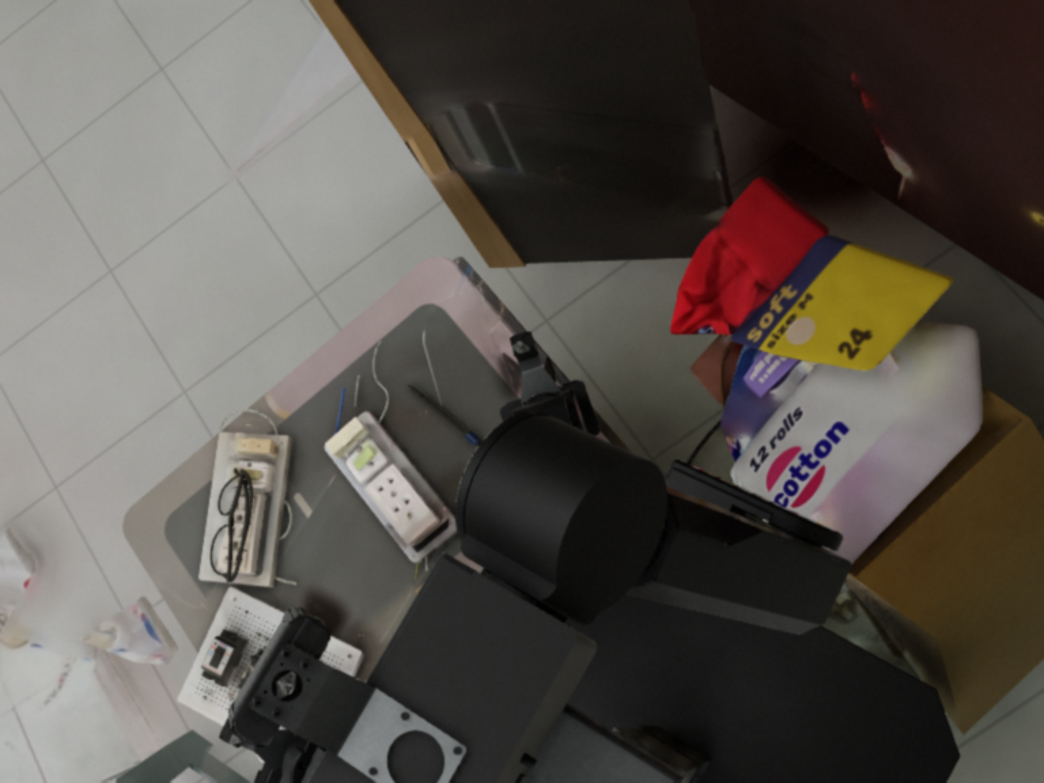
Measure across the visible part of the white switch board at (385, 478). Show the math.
Real span ≈ 7.7 cm
Opposite edges: (361, 496), (410, 462)
Span in the image = √((410 − 361)² + (496 − 462)²) = 60 px
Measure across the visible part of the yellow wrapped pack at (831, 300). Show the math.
Real span ≈ 15.3 cm
Opposite edges: (795, 267), (890, 352)
Span in the image = √((890 − 795)² + (352 − 267)²) = 127 px
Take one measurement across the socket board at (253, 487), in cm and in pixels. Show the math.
Real span ≈ 19.9 cm
Opposite edges: (247, 584), (257, 433)
Span in the image = √((257 − 247)² + (584 − 433)²) = 151 px
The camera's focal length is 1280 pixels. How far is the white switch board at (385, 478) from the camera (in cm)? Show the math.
Distance from the camera = focal length × real span / span in the image = 1280 × 7.7 / 60 = 164.3 cm
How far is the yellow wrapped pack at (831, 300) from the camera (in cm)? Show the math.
Distance from the camera = focal length × real span / span in the image = 1280 × 15.3 / 127 = 154.2 cm
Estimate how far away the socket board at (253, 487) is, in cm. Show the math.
Distance from the camera = focal length × real span / span in the image = 1280 × 19.9 / 151 = 168.7 cm
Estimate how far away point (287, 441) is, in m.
1.693
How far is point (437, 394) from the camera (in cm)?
167.0
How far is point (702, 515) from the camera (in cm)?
100.6
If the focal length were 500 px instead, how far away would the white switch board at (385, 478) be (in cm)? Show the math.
Distance from the camera = focal length × real span / span in the image = 500 × 7.7 / 60 = 64.2 cm
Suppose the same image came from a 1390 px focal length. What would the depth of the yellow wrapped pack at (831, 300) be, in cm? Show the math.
Distance from the camera = focal length × real span / span in the image = 1390 × 15.3 / 127 = 167.5 cm
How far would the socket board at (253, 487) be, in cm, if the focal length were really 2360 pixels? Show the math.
Distance from the camera = focal length × real span / span in the image = 2360 × 19.9 / 151 = 311.0 cm
